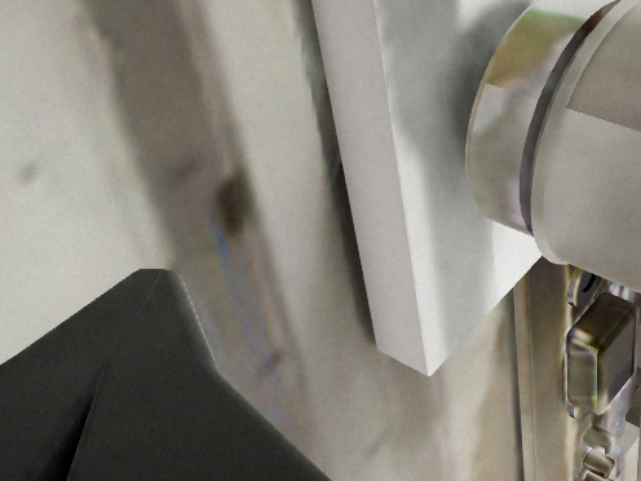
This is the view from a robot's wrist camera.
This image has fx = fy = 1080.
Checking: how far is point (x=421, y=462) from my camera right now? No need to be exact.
roughly 31 centimeters
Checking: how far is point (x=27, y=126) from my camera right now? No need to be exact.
roughly 16 centimeters
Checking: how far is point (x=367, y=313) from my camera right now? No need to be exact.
roughly 25 centimeters
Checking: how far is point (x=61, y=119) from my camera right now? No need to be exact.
roughly 16 centimeters
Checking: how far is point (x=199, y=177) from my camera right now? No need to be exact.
roughly 19 centimeters
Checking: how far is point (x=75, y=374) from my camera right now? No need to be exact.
roughly 7 centimeters
